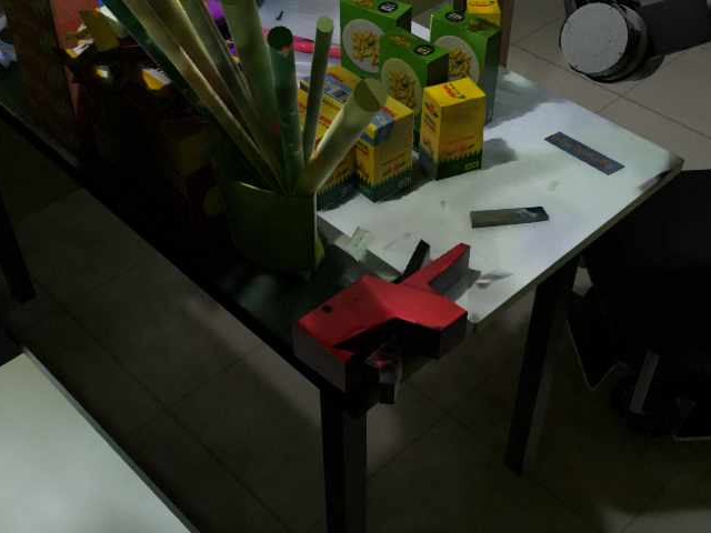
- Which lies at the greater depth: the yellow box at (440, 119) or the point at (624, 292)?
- the point at (624, 292)
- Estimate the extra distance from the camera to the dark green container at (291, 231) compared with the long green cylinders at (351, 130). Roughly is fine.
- 0.3 meters
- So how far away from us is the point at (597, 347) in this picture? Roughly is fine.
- 1.8 meters
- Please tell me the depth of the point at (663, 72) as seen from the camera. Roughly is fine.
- 2.7 meters
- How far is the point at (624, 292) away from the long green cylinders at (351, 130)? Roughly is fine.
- 1.1 meters
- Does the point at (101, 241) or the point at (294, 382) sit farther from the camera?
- the point at (101, 241)
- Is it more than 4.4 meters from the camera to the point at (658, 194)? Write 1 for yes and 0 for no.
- 0
